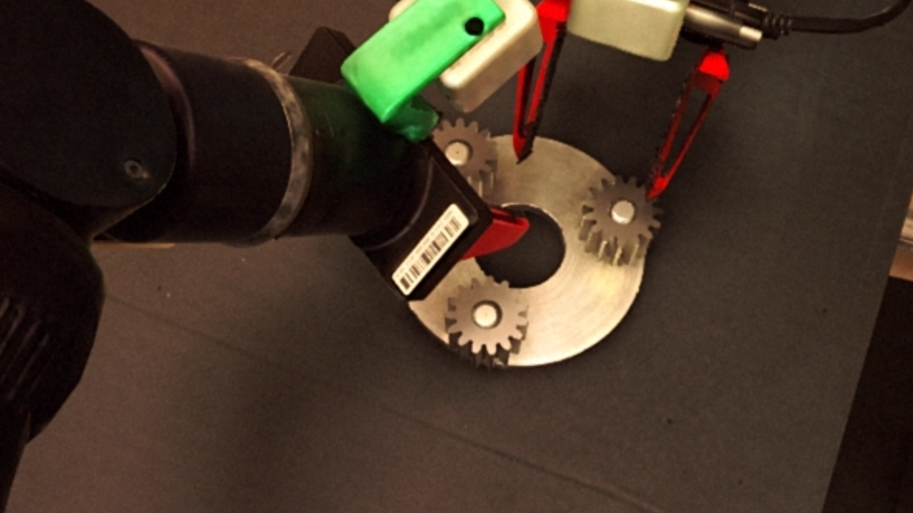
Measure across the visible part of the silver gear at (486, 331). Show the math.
Actual size: about 4.4 cm
Opposite edges: (486, 280), (486, 364)
Apparent size = 364 - 280 = 84 px
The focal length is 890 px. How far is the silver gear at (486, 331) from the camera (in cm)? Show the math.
Depth = focal length * actual size / apparent size = 890 * 4.4 / 84 = 46.6 cm
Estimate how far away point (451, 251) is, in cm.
34.2
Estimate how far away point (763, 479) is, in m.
0.454
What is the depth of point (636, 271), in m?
0.479
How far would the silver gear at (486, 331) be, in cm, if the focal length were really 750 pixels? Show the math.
Depth = focal length * actual size / apparent size = 750 * 4.4 / 84 = 39.3 cm
